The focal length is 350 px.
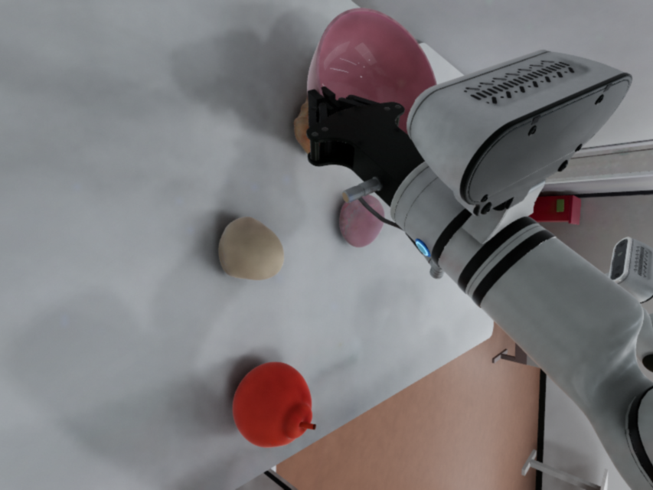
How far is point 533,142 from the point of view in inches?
5.09

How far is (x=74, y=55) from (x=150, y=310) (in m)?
0.20

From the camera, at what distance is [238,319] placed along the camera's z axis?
364mm

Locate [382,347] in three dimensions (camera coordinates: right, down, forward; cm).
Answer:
(8.9, 16.1, 54.7)

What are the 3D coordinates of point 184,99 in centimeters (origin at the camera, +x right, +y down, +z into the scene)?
(-12.4, -12.8, 31.7)

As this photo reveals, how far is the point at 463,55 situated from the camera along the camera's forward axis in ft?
2.10

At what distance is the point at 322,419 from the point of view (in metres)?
0.46

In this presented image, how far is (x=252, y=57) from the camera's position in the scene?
0.36 meters

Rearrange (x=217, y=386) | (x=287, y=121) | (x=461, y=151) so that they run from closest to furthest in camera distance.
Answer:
(x=461, y=151) → (x=217, y=386) → (x=287, y=121)

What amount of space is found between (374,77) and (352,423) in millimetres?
1646

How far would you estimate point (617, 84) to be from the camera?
13.5 cm

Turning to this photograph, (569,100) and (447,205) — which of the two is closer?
(569,100)

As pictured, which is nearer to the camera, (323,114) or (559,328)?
(559,328)

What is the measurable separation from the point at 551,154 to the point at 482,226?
4.8 centimetres

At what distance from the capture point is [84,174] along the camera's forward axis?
0.27 metres

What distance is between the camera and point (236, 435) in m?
0.37

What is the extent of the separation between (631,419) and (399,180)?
17.1cm
